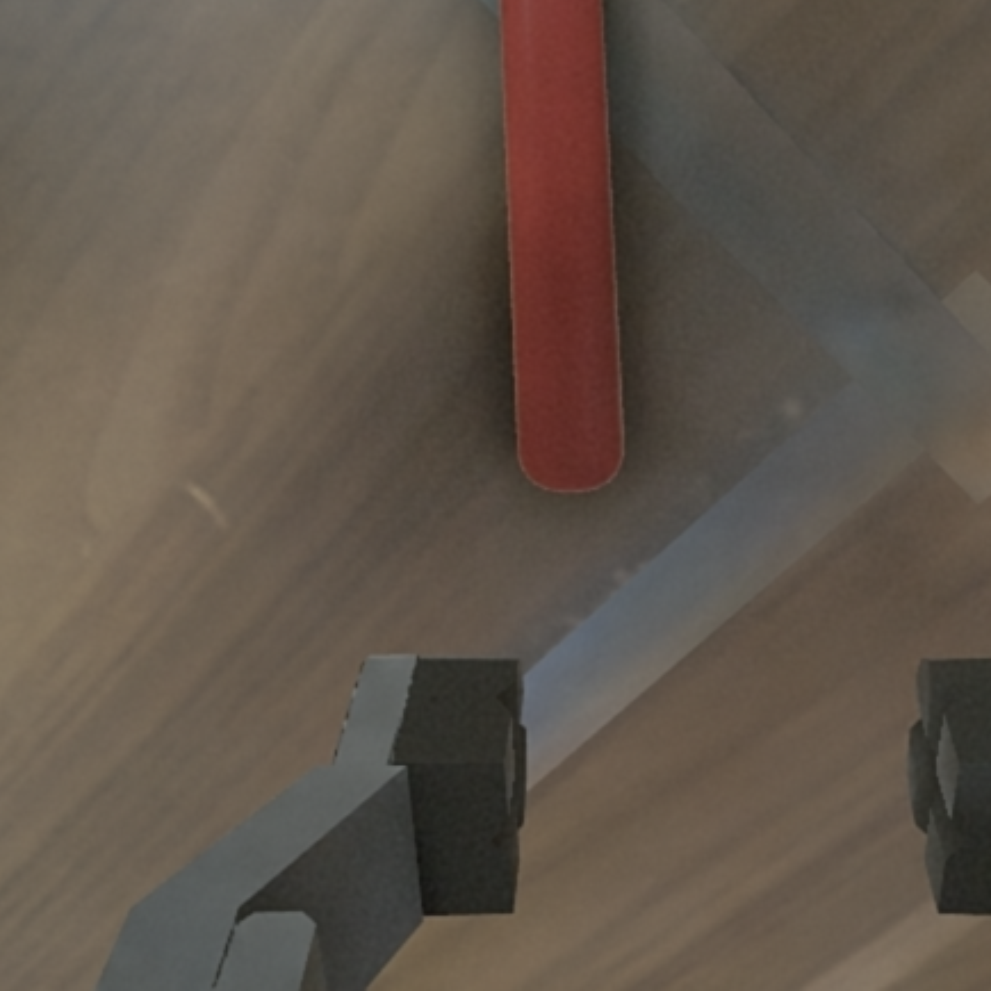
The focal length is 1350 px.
How far must you still advance to be level with the spot at [707, 210]?
a. 8.8 centimetres b. 16.9 centimetres c. 4.6 centimetres
-> a. 8.8 centimetres
How far forward of the tool tip is the spot at [390, 518], along the tool axis?
a. 4.2 centimetres b. 8.6 centimetres
-> b. 8.6 centimetres
Is the gripper lined up with the spot at [390, 518] to within 3 centimetres?
a. No b. Yes
-> a. No
vertical offset, wrist-cam image, gripper line to the spot at [707, 210]
a. 2.1 centimetres up b. 2.1 centimetres down
-> a. 2.1 centimetres up
